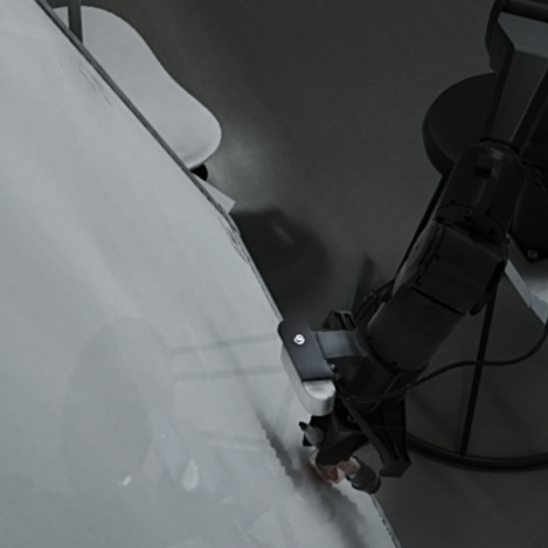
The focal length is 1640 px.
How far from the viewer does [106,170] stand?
4.542 feet

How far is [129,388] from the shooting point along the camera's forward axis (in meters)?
0.995

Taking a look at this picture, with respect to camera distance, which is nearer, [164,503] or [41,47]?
[164,503]

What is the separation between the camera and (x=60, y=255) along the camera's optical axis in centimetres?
104.9

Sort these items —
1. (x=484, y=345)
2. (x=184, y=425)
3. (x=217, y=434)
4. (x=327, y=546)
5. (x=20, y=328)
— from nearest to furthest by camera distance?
(x=20, y=328), (x=184, y=425), (x=217, y=434), (x=327, y=546), (x=484, y=345)

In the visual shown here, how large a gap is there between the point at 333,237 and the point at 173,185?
122.6cm

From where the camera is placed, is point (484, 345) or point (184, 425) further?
point (484, 345)

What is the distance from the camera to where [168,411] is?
1.049m

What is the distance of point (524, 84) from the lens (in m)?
1.305

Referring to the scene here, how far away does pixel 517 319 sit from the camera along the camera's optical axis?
2729 mm

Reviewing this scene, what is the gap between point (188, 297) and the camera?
4.458ft

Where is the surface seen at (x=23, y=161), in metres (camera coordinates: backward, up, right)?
(-1.122, 0.076, -0.169)

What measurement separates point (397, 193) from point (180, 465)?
2.018 metres

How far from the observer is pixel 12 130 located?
1151 mm

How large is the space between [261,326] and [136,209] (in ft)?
0.865

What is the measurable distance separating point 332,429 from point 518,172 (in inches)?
10.20

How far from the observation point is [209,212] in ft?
5.853

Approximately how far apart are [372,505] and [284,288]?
125.1 centimetres

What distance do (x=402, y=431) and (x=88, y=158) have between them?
337mm

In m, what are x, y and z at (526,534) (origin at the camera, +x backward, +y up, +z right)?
(-2.386, -0.382, 0.370)

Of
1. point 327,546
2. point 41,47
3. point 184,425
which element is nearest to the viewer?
point 184,425

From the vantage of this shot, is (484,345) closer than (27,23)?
No

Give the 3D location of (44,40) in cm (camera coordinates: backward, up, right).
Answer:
(-151.1, 21.2, -20.8)
